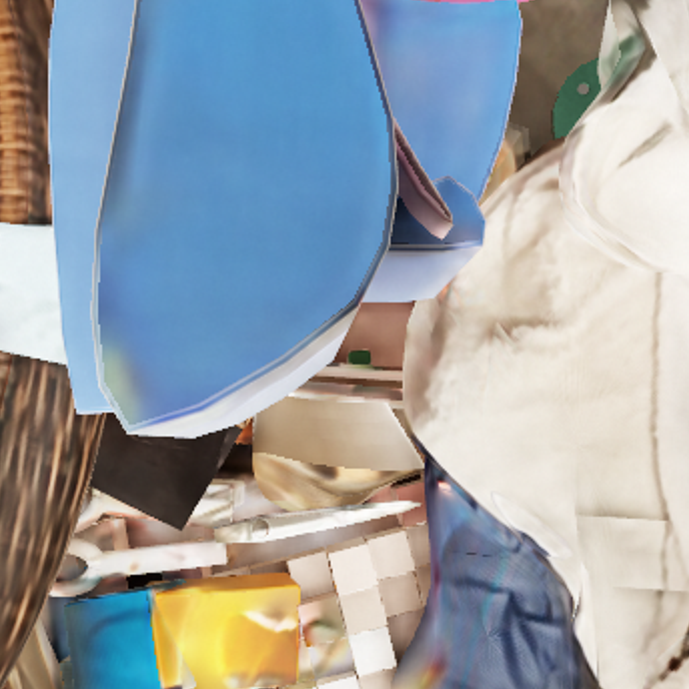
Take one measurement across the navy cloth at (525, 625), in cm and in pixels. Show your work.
True span: about 9.0 cm
Edges: (424, 610), (596, 637)
Apparent span = sqrt((596 - 424)^2 + (637 - 610)^2) = 174 px
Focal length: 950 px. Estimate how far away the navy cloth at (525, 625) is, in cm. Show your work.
Distance from the camera = focal length * true span / apparent span = 950 * 9.0 / 174 = 49.1 cm
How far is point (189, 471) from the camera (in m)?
0.56
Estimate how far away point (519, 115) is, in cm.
118.8
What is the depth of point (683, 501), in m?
0.52
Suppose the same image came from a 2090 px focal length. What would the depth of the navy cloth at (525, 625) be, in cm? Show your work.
Distance from the camera = focal length * true span / apparent span = 2090 * 9.0 / 174 = 108.1 cm
